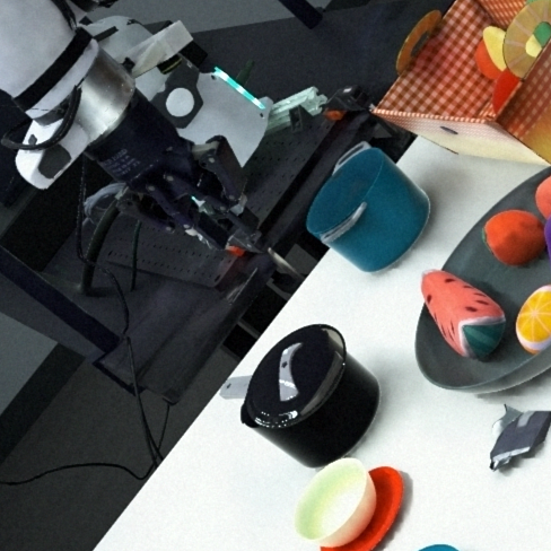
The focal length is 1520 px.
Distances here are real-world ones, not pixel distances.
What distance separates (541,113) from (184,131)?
581 mm

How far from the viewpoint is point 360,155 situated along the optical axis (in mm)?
1621

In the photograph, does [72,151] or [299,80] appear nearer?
[72,151]

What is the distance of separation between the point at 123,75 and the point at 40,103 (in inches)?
3.11

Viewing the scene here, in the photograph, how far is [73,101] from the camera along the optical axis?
1291 mm

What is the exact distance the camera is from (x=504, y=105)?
4.513 feet

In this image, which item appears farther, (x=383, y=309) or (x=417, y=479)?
(x=383, y=309)

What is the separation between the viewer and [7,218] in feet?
8.095

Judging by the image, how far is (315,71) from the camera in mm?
2049

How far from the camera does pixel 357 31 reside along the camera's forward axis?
2023 mm

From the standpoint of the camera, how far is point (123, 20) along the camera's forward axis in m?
1.834

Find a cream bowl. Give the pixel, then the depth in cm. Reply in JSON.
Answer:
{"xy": [347, 480], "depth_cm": 133.5}

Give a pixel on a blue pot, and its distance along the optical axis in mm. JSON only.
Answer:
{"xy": [372, 230], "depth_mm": 1550}

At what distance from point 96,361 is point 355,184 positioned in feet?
1.648

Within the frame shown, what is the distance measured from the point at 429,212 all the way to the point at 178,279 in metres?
0.426

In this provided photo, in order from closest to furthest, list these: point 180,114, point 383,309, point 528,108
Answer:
1. point 528,108
2. point 383,309
3. point 180,114

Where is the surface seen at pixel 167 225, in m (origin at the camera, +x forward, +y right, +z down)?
(1.428, -0.101, -0.047)

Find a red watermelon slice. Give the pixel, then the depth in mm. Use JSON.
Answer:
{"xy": [471, 322], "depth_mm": 1254}

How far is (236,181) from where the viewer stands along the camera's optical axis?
137.1cm

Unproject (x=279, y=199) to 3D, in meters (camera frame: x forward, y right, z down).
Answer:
(1.806, 0.005, -0.090)
